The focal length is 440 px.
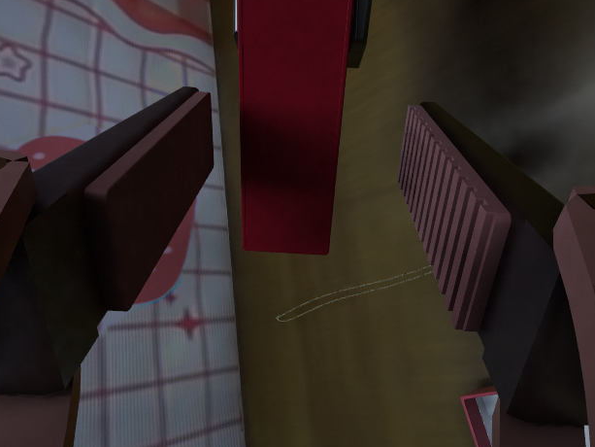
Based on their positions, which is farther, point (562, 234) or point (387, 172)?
point (387, 172)

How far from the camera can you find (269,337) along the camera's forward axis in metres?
0.354

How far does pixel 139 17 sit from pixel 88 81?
88 millimetres

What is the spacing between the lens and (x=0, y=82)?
0.986 ft

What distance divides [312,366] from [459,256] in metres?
0.274

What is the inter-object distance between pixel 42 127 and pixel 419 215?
0.312 metres

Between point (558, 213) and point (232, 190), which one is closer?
point (558, 213)

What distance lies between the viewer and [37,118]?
312 millimetres

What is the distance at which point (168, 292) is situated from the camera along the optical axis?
347 mm

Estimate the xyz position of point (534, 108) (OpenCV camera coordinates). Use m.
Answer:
(0.123, -0.060, 0.220)

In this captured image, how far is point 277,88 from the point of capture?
0.100 meters

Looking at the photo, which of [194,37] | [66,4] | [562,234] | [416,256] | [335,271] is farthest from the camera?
[194,37]

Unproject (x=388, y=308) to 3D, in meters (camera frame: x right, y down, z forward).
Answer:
(0.058, 0.053, 0.275)

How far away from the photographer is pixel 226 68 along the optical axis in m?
0.431

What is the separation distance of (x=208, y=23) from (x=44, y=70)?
0.632ft

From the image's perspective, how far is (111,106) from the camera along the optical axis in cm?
35.1

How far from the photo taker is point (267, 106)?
10.2 centimetres

